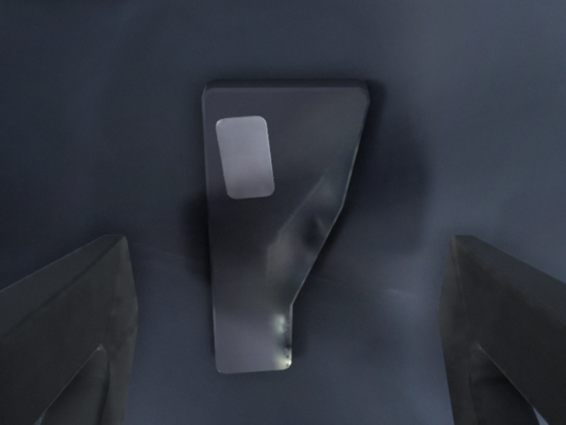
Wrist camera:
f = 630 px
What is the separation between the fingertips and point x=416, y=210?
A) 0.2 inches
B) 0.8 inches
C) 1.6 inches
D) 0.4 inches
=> B
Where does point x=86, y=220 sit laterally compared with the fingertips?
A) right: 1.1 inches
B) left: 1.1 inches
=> B
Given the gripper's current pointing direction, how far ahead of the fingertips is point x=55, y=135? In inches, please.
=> 0.3 inches
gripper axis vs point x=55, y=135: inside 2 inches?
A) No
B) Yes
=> B
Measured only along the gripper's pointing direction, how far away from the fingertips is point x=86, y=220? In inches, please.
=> 0.3 inches
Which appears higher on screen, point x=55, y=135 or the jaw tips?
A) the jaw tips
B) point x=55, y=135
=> B
